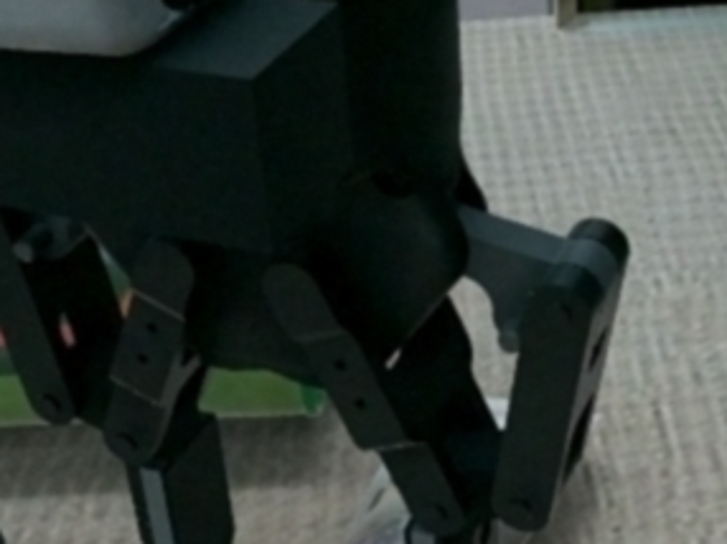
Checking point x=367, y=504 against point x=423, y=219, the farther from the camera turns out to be point x=367, y=504.
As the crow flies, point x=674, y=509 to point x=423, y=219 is 8 inches.
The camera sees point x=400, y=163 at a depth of 10 inches.
